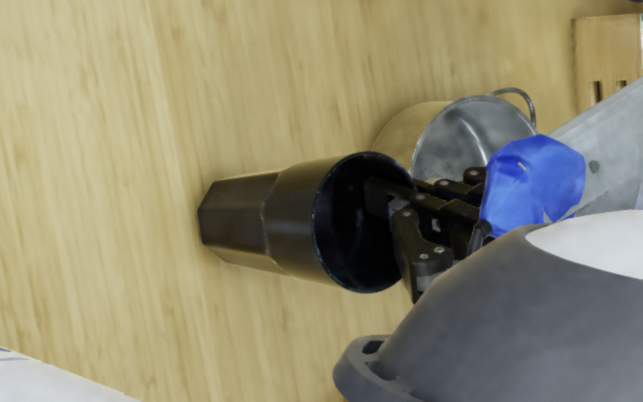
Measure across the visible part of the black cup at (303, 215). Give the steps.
Physical size ~ 6.7 cm
Edges: (293, 277), (314, 158)
Size in pixels = sqrt((314 - 293)**2 + (277 - 158)**2) = 121 px
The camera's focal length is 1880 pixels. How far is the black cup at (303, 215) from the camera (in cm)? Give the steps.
Depth = focal length * physical size / size in pixels = 1880 * 6.7 / 121 = 104.1 cm
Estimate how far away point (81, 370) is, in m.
1.069
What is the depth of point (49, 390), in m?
0.414
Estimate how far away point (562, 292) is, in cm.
38.8
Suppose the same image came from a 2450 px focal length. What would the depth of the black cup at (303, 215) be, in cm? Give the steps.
Depth = focal length * physical size / size in pixels = 2450 * 6.7 / 121 = 135.7 cm
